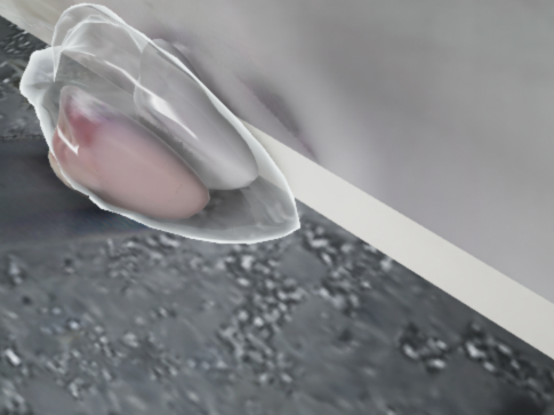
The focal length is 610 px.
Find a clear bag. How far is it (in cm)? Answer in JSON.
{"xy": [90, 105], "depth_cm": 26.7}
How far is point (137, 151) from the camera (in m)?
0.257
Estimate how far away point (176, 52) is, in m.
0.285
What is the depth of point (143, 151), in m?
0.257
